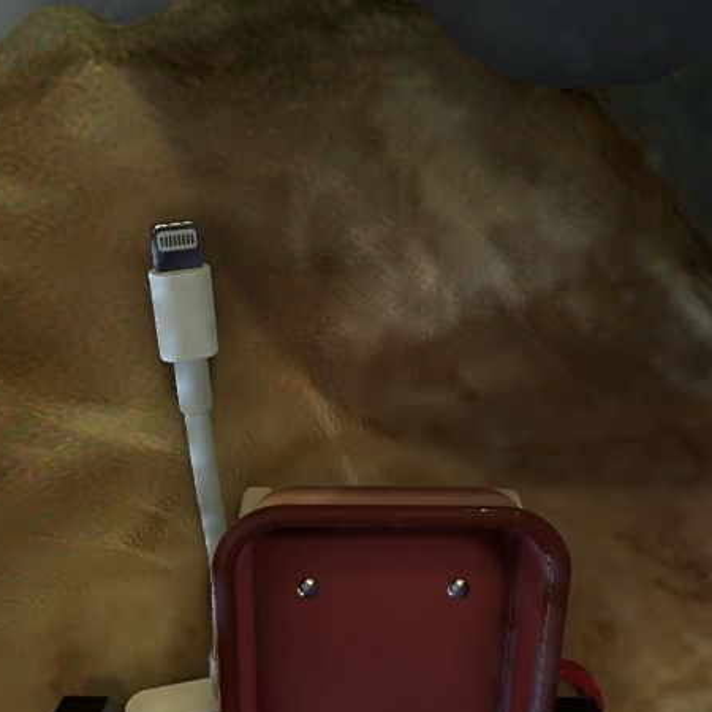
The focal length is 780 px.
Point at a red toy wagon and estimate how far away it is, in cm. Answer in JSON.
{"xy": [410, 624], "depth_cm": 12.9}
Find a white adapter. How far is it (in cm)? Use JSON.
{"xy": [190, 328], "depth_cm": 11.2}
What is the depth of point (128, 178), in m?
0.101
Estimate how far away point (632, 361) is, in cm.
11.5
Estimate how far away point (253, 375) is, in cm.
13.4
